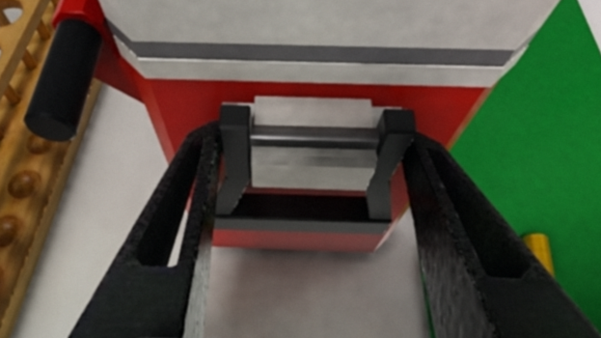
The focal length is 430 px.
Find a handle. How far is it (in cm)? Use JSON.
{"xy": [389, 147], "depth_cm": 11.5}
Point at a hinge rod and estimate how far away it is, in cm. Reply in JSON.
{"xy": [63, 60], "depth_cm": 10.6}
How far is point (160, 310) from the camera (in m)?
0.069
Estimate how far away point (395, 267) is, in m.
0.240
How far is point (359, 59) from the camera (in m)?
0.110
